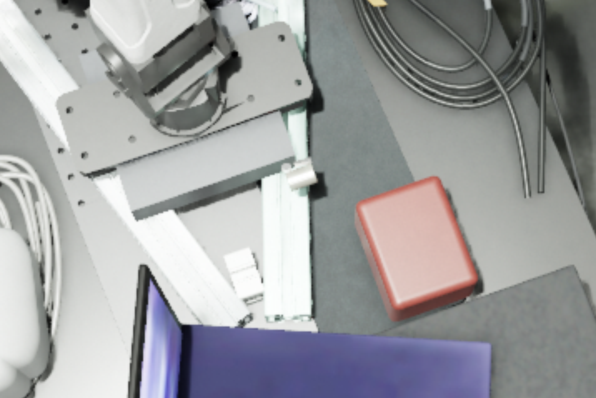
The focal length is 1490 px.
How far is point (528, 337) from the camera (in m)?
1.131
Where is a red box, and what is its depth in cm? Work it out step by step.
Pixel: (403, 240)
Endpoints: (394, 190), (437, 307)
Size in the image = sqrt((437 - 394)^2 + (307 - 190)^2) = 125 px
Real size: about 10.3 cm
Distance = focal length * real size / size in the image = 1490 * 10.3 / 125 = 122.8 cm
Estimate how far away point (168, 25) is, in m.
1.036
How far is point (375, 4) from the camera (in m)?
1.306
